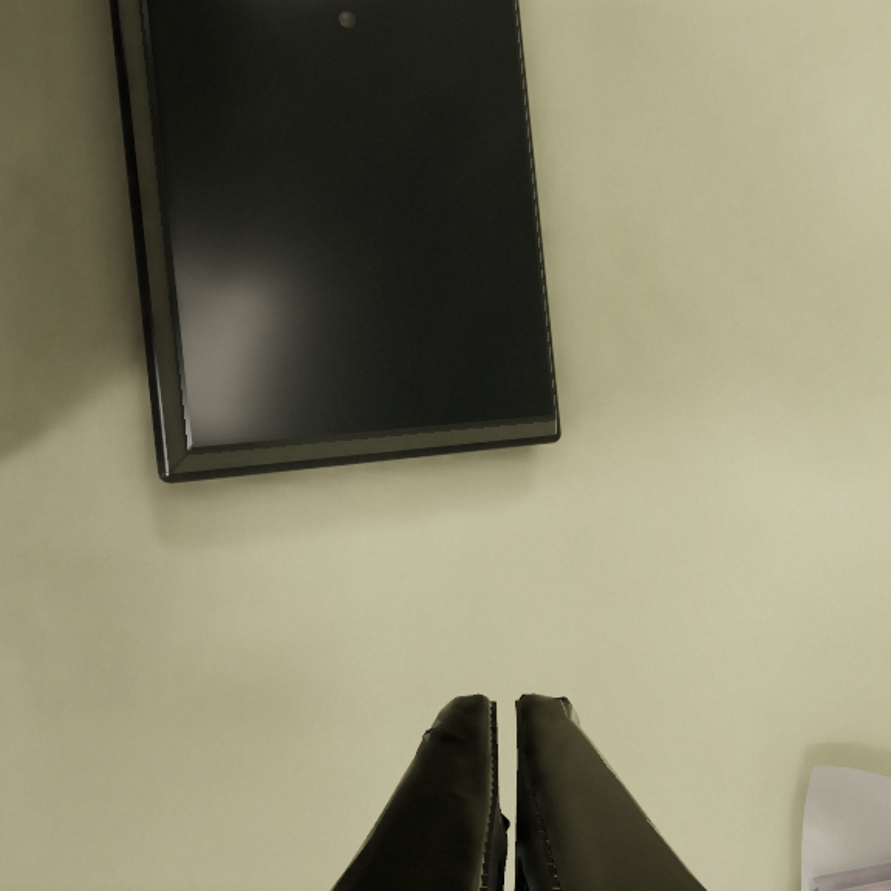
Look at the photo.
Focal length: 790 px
In the left-right direction, the black box lid seen at (x=293, y=325) is displaced from the claw by 0.05 meters to the left.
The side offset from the fingertips to the spot at pixel (x=95, y=317) works out to 0.10 meters to the left.
The axial distance from the jaws to the black box lid seen at (x=293, y=325) is 0.13 meters.
In the left-right direction, the spot at pixel (x=692, y=268) is displaced from the claw by 0.07 meters to the right.
The TCP, moving up or down in the tool frame to center on the spot at pixel (x=95, y=317), needs to go 0.01 meters up.
